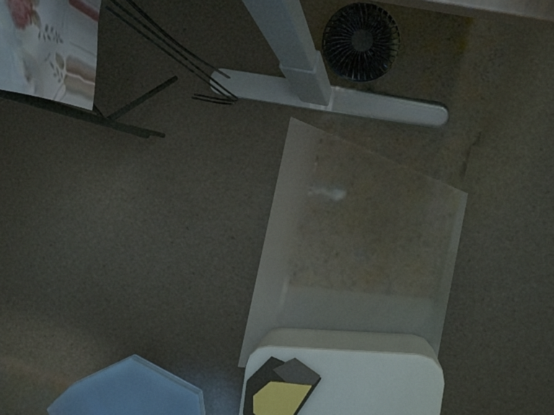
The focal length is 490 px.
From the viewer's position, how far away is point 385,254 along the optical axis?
53.55 inches

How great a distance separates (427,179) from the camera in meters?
1.338

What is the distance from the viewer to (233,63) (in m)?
1.436

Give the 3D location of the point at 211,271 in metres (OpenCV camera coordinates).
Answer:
(-0.193, 0.191, 1.456)

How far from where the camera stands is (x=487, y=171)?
1317 mm

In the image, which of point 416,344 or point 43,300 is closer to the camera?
point 416,344

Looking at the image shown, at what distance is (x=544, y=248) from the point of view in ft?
4.246

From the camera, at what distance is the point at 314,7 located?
4.566 feet

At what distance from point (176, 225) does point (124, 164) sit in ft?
0.811

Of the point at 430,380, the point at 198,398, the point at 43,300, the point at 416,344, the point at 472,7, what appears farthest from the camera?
the point at 43,300

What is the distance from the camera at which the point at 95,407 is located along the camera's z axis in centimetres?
107.2

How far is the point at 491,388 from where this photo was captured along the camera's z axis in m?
1.322

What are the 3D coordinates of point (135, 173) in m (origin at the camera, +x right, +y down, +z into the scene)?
(-0.427, -0.104, 1.494)

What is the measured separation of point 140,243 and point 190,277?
188mm

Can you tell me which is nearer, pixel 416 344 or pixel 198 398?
pixel 198 398

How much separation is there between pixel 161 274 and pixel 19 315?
1.654ft

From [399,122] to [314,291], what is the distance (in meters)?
0.522

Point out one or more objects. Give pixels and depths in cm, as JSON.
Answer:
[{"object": "floor fan", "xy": [374, 44], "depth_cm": 128.3}]
